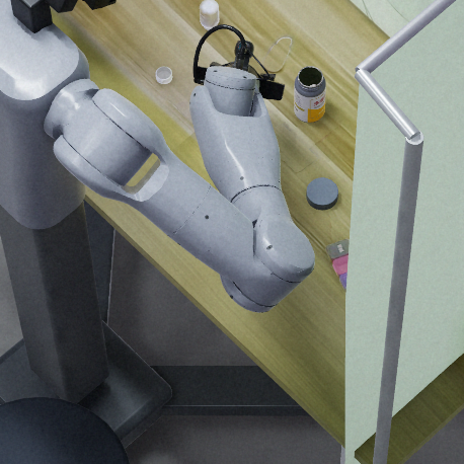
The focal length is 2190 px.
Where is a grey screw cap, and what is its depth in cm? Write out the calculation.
Pixel: (326, 187)
Endpoints: (305, 194), (338, 194)
Size in pixels = 338 - 305 = 33 px
Physical size ≈ 5.2 cm
Distance = focal length · physical size / size in pixels = 2190 · 5.2 / 33 = 345.1 cm
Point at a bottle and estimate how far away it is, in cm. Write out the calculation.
Pixel: (314, 103)
Endpoints: (293, 94), (325, 94)
Size in pixels = 325 - 293 = 32 px
Physical size ≈ 5.2 cm
Distance = focal length · physical size / size in pixels = 2190 · 5.2 / 32 = 355.9 cm
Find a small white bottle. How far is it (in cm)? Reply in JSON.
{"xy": [211, 18], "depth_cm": 368.4}
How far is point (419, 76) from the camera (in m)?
2.577
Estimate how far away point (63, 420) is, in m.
3.652
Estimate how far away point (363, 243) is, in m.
2.808
